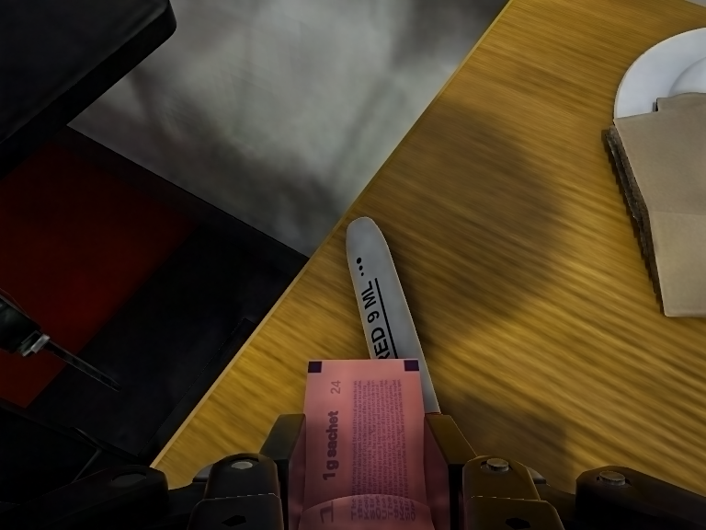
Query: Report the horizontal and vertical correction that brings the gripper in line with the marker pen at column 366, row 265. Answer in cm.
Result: right by 0.2 centimeters, up by 4.9 centimeters
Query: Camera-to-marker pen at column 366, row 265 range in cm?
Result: 20.6 centimeters
